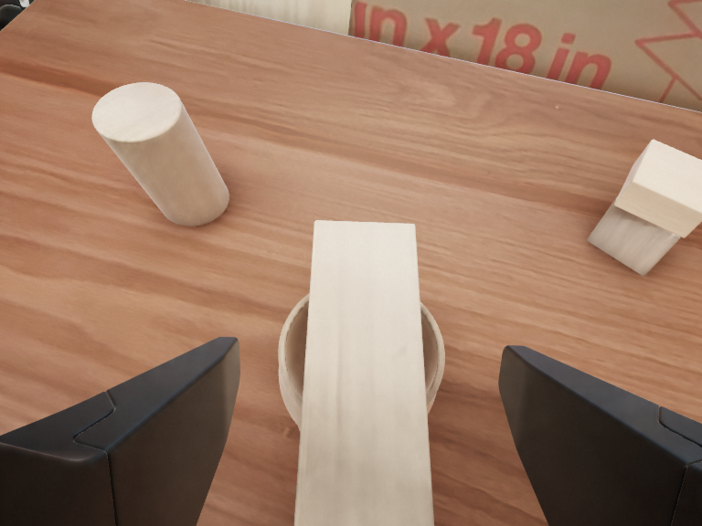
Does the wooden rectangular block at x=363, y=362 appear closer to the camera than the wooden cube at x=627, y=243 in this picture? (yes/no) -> Yes.
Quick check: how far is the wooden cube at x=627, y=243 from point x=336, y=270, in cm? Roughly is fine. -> 15 centimetres.
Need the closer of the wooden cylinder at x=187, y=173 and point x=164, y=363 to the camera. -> Point x=164, y=363.
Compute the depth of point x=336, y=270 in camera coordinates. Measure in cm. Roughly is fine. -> 14 centimetres.
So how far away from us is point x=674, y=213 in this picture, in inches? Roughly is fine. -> 8 inches.
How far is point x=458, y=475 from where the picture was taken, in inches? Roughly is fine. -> 7 inches.
